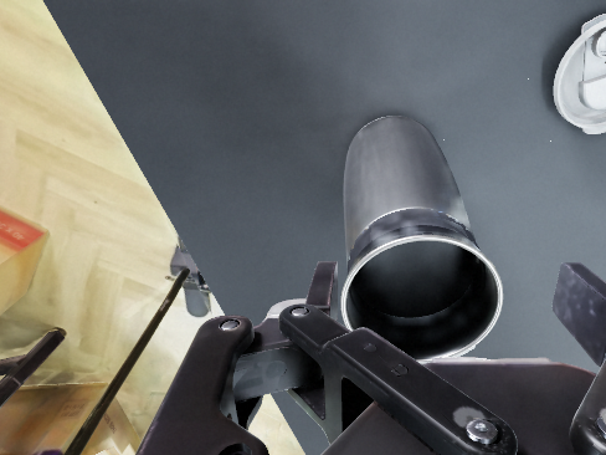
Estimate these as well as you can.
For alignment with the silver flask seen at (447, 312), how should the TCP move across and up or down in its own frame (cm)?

The sideways and vertical offset from the gripper's axis to the silver flask seen at (447, 312) is 2.1 centimeters right and 5.7 centimeters down.

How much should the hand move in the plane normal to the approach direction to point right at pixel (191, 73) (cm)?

To center pixel (191, 73) on the tool axis, the gripper moves 18.6 centimeters left and 8.3 centimeters up.

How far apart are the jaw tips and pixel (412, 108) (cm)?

That's about 25.2 centimeters.

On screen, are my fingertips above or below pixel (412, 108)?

The fingertips appear below pixel (412, 108) in the picture.

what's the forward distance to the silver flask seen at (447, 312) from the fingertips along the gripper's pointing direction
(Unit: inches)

About 2.4 inches along the axis.

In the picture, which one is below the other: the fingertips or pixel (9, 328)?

Pixel (9, 328) appears below the fingertips in the picture.

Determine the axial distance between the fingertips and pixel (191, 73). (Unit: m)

0.242 meters ahead.

